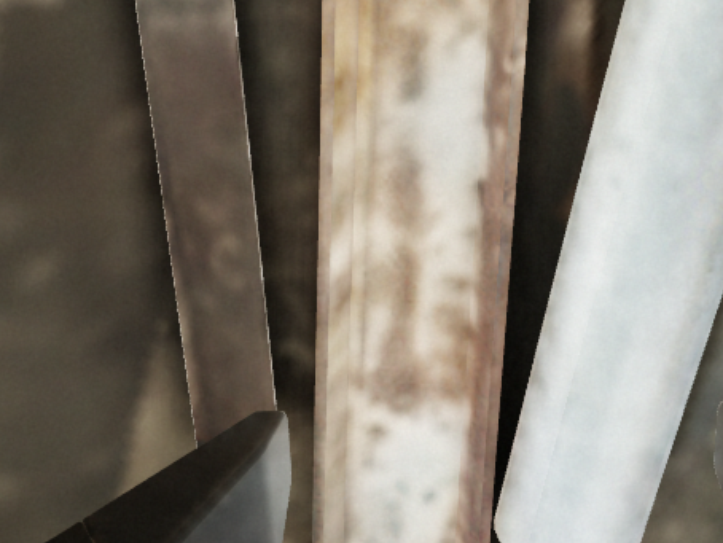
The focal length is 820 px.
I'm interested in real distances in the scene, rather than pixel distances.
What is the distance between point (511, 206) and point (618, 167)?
0.104 ft

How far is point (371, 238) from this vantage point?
182 mm

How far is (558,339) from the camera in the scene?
16.6cm

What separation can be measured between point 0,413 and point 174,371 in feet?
0.14

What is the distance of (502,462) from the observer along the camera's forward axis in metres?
0.21

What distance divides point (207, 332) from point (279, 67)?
0.199 feet

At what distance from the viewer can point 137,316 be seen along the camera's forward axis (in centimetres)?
19.6

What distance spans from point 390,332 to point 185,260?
49 mm

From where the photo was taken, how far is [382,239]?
0.18 m

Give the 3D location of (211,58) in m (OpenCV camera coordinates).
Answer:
(-0.031, -0.045, 0.169)

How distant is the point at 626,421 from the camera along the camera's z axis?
0.16m

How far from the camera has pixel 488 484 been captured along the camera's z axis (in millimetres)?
195

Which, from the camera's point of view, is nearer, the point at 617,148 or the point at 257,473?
the point at 257,473

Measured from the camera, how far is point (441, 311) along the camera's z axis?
0.618 feet

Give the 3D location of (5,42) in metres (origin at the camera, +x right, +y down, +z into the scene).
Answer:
(-0.076, -0.049, 0.177)

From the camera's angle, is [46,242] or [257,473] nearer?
[257,473]

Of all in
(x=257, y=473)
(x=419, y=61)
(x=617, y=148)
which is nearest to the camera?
(x=257, y=473)
